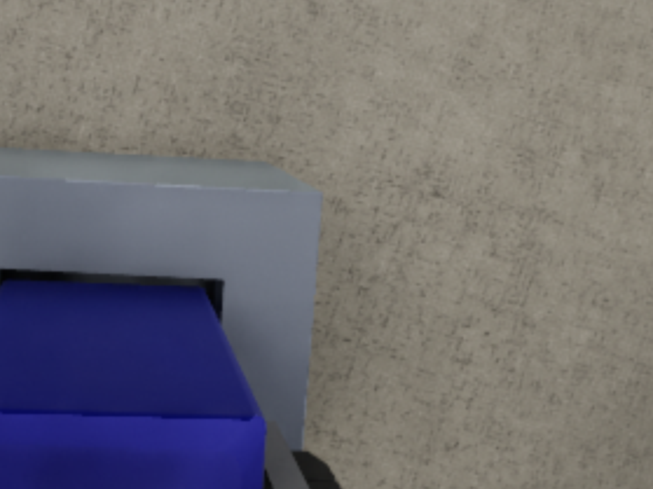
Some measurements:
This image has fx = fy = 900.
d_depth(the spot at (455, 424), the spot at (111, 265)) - 11 cm.
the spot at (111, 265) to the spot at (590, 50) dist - 17 cm.
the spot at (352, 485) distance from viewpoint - 29 cm.
